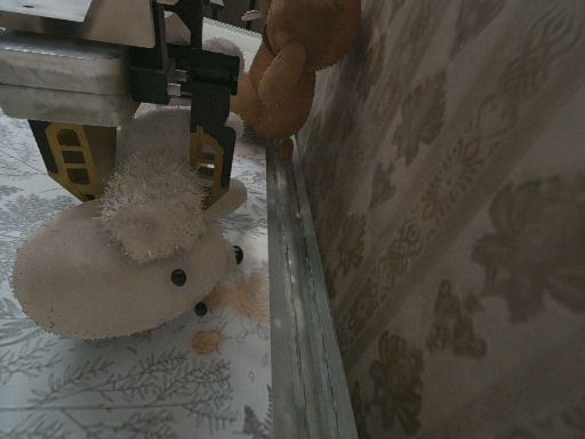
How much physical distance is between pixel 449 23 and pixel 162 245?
0.25 meters

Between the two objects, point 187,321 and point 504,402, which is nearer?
point 504,402

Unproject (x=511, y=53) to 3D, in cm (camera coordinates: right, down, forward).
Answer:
(12.0, -9.1, 17.7)

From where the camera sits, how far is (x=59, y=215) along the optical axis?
17.3cm

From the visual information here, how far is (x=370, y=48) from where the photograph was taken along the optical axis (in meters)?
0.37

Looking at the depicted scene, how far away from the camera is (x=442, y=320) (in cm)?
19.3

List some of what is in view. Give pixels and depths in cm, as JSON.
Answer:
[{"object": "white plush toy", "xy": [173, 247], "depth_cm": 16.4}]

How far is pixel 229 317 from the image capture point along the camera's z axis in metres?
0.25

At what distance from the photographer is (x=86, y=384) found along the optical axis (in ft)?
0.61

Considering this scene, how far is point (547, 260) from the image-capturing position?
0.14 m

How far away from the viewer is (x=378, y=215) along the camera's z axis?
0.952 ft

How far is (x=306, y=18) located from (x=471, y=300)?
0.31m

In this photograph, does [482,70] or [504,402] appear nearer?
[504,402]

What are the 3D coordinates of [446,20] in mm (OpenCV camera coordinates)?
(114, -148, 240)

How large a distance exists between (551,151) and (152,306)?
0.677 feet

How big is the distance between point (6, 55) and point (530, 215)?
0.689ft

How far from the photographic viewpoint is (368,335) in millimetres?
273

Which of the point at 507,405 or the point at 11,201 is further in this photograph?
the point at 11,201
